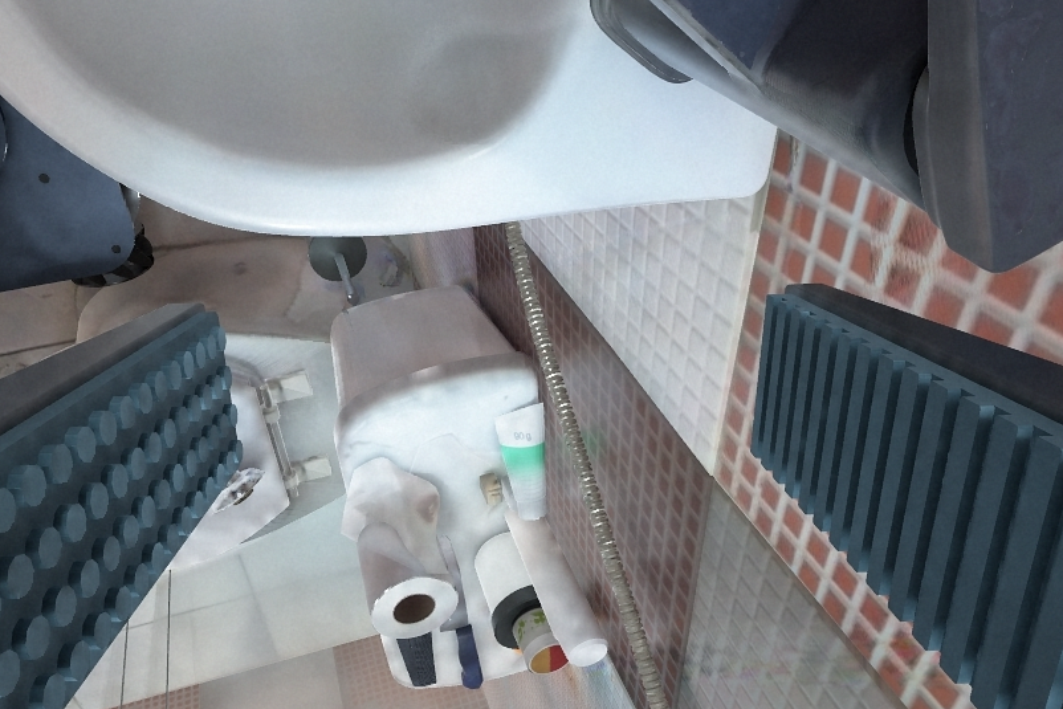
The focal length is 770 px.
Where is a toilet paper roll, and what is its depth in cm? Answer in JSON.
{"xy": [410, 541], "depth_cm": 80.0}
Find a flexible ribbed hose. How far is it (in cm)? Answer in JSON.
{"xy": [562, 410], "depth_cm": 63.9}
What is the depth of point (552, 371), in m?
0.645
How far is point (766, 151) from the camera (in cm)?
35.1
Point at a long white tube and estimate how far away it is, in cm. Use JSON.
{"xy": [570, 614], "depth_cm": 77.5}
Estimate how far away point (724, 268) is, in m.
0.419
